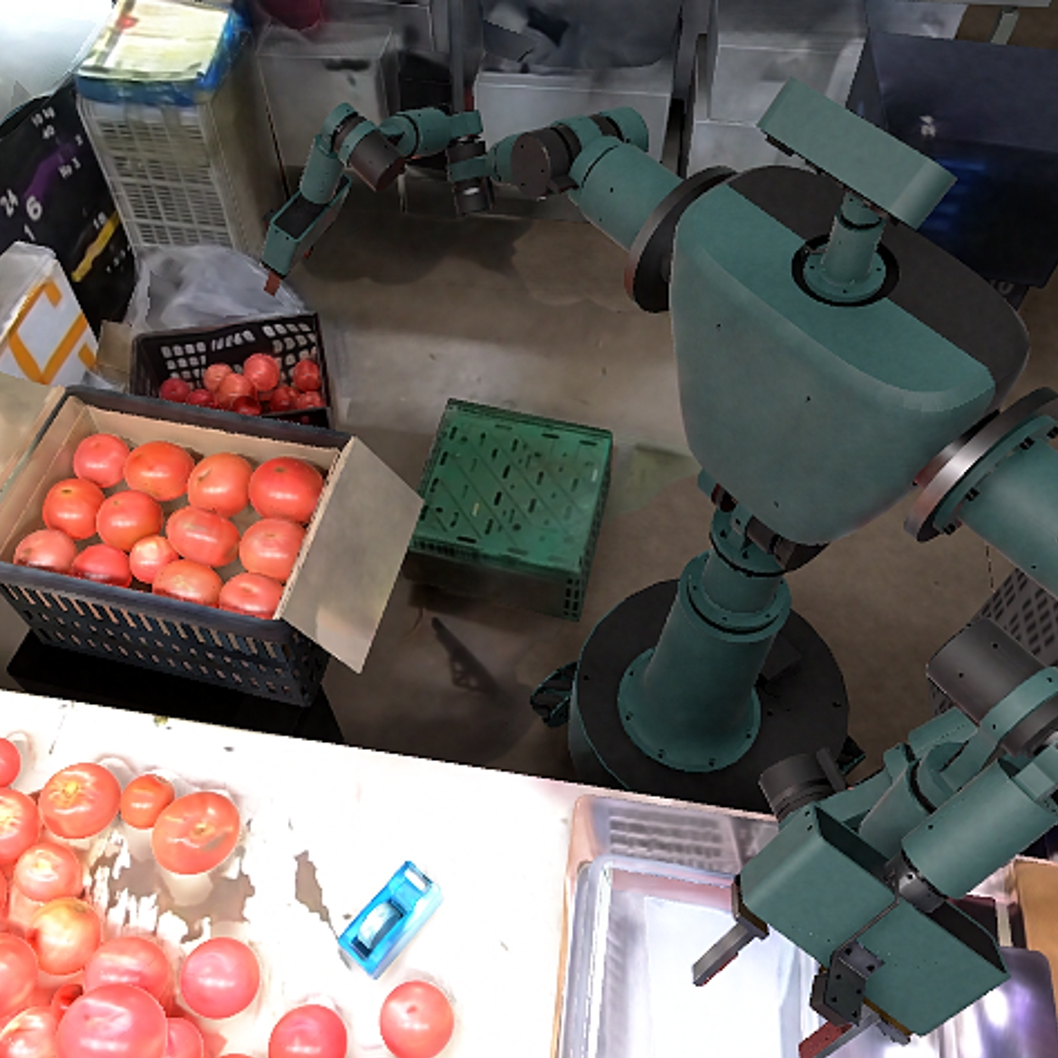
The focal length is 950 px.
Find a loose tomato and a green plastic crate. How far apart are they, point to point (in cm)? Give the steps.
Loose tomato: pixel (417, 1032), depth ≈ 90.8 cm
Green plastic crate: pixel (522, 486), depth ≈ 210.8 cm
Difference in the image plane ≈ 61.8 cm
Depth difference = 210.8 − 90.8 = 120.0 cm
Straight-line distance = √(difference in the image plane² + depth difference²) = √(61.8² + 120.0²) = 135.0 cm
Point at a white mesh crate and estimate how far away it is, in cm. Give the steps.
Position in the image: (189, 148)
Edges: (109, 194), (272, 139)
Apparent span = √((272 − 109)² + (194 − 139)²) = 172 px
Physical span ≈ 47.5 cm
Depth = focal length × physical span / apparent span = 950 × 47.5 / 172 = 262.4 cm
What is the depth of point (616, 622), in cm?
181.9
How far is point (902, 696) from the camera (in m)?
1.99
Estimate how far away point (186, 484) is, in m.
1.43
